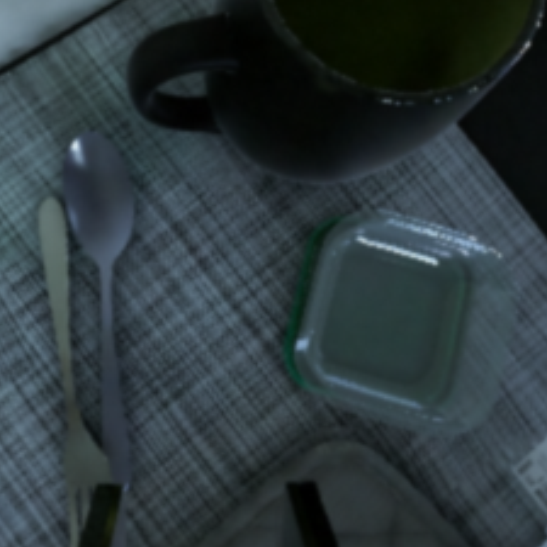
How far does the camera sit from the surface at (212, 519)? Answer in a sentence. It's roughly 223 millimeters from the lens.
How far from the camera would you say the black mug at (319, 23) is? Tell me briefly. About 212 millimeters from the camera.
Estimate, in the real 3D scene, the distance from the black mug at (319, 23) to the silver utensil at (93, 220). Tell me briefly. Best guess: 156 millimeters.
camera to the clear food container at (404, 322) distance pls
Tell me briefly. 238 millimeters.
